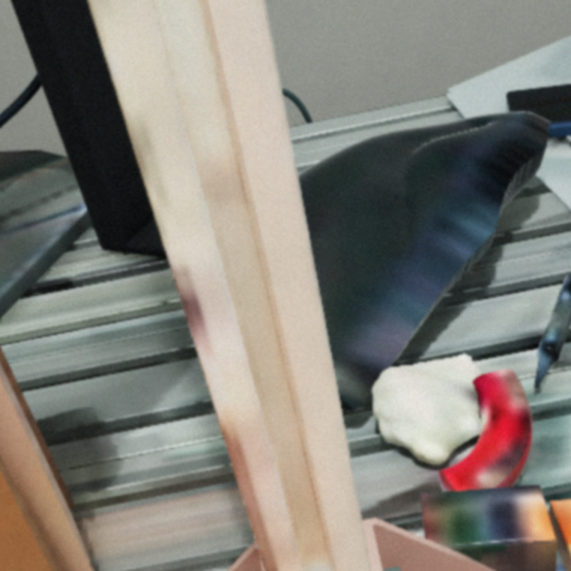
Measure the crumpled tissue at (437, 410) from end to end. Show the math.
True span ≈ 4.2 cm
Edges: (378, 422), (477, 403)
Span in pixels = √((477 - 378)² + (422 - 403)²) = 101 px
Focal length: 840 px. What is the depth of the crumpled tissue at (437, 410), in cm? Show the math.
Depth = focal length · true span / span in pixels = 840 · 4.2 / 101 = 34.9 cm
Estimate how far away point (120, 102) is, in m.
0.154
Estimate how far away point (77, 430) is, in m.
0.404
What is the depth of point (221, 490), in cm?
35.4
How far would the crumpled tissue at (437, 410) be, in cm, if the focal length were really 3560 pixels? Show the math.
Depth = focal length · true span / span in pixels = 3560 · 4.2 / 101 = 148.0 cm
